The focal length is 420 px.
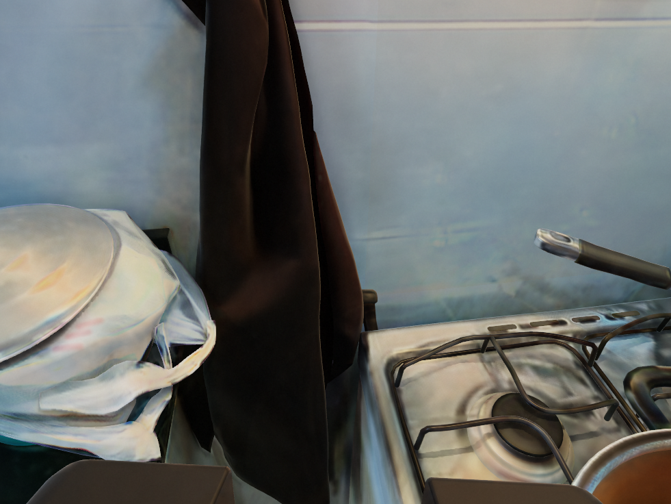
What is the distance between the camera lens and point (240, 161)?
339 mm

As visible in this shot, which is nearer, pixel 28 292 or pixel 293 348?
pixel 28 292

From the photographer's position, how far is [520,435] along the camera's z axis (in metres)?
0.376

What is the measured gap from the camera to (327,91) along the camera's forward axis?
0.402m

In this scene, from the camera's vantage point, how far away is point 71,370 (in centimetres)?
28.9

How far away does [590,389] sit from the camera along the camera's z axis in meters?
0.452

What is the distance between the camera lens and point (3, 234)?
322mm

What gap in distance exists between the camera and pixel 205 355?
0.346 meters

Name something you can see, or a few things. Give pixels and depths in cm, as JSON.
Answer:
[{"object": "pan support", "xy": [569, 476], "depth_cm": 33.7}, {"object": "small steel saucepan", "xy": [654, 272], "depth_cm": 37.7}, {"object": "dark brown hanging apron", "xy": [266, 216], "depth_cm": 40.5}]

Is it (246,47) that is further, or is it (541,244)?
(541,244)

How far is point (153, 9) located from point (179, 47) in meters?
0.032

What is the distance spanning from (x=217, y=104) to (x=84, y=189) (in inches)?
7.88

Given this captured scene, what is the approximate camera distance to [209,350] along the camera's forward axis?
0.354 m

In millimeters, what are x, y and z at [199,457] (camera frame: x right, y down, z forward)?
(-208, 315, 644)

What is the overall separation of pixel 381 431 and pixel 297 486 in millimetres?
212

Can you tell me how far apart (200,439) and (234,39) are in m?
0.552

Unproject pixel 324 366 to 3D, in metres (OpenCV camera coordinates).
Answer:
(-0.015, 0.152, 0.561)
